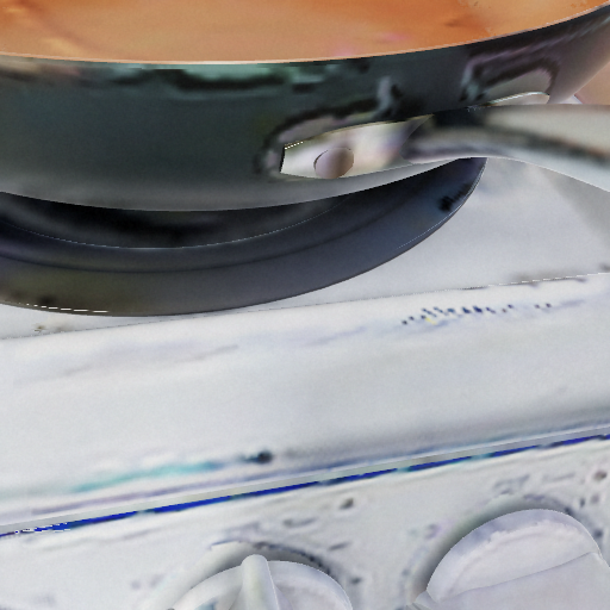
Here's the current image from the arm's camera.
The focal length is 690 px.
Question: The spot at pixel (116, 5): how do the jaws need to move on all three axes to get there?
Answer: Left 6.4 cm, up 11.6 cm, forward 18.0 cm.

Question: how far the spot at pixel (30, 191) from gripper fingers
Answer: 10.9 cm.

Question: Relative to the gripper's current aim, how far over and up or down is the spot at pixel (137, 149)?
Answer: Left 2.7 cm, up 9.9 cm.

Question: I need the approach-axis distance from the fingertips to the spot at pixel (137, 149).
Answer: 2.0 cm.

